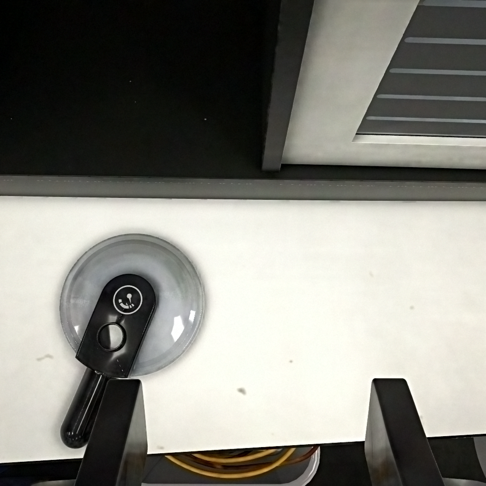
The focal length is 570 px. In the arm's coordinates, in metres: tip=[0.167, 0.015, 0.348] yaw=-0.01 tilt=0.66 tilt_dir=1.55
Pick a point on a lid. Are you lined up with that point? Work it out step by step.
Lid: pixel (142, 291)
Where the gripper would land if it went straight down: (243, 387)
Gap right in the image ≈ -0.089 m
Gap up in the image ≈ 0.082 m
Image right, in the arm's axes = (cos(yaw), sin(yaw)) = (cos(-0.01), sin(-0.01)) = (1.000, -0.010)
Image up, in the arm's axes = (-sin(yaw), cos(yaw)) = (0.010, 1.000)
Move = gap right × image right + gap up × image up = -0.089 × (1.000, -0.010) + 0.082 × (0.010, 1.000) = (-0.088, 0.083) m
Goal = tip + move = (0.167, 0.015) + (-0.088, 0.083) = (0.079, 0.098) m
Distance to move = √((-0.088)² + 0.083²) = 0.121 m
Lined up (within 0.02 m)? 0.121 ≥ 0.02, so no
